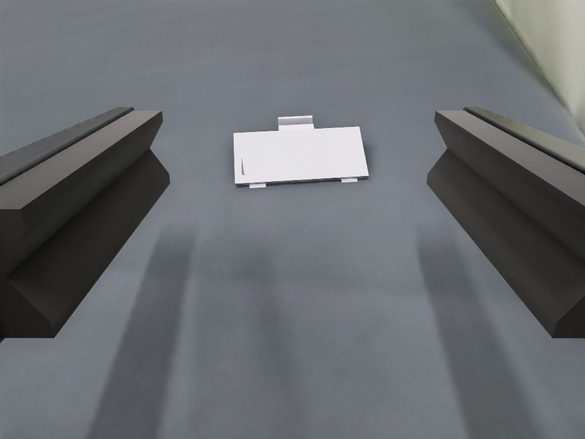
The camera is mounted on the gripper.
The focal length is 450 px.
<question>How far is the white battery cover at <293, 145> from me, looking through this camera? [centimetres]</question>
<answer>Somewhere near 17.3 cm.</answer>
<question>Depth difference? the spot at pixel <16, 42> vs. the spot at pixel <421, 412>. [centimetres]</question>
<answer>The gap is 13.9 cm.</answer>
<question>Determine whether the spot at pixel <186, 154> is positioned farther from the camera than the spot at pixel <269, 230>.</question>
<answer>Yes.</answer>
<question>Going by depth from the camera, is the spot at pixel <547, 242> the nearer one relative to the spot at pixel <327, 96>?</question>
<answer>Yes.</answer>
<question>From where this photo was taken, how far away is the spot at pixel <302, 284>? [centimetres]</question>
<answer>Around 13.6 cm.</answer>
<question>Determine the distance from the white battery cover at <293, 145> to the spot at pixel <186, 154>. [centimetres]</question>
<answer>Estimated: 4.3 cm.</answer>
